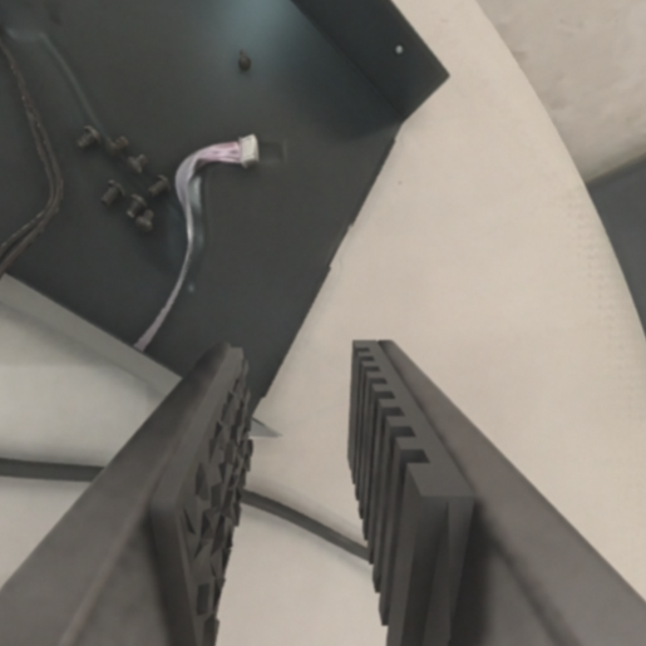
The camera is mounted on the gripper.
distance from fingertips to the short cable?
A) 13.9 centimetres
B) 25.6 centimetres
A
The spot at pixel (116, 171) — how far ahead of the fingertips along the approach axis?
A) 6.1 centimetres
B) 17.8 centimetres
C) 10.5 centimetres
C
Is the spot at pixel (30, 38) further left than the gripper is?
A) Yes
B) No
A
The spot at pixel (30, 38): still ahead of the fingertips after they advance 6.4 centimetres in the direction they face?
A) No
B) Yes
B
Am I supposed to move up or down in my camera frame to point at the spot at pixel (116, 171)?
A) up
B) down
A
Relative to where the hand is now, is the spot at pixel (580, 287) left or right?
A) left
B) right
B
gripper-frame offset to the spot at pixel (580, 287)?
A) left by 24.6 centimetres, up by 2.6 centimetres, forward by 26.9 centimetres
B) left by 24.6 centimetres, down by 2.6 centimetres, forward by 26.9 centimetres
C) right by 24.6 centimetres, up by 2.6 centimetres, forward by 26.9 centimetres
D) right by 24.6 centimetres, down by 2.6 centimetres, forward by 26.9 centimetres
D
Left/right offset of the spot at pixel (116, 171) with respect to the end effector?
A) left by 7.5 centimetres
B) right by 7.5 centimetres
A
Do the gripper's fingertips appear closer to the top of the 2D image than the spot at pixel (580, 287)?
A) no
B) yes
A
